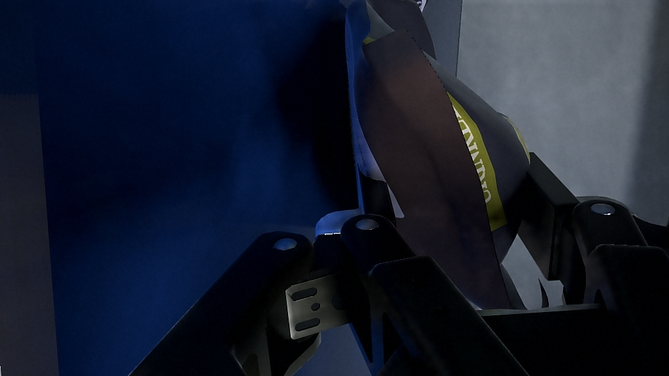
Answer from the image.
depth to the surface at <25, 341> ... 4.7 in
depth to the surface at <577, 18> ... 14.1 in
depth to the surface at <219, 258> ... 6.4 in
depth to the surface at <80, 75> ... 4.4 in
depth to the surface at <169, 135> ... 5.4 in
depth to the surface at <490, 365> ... 3.0 in
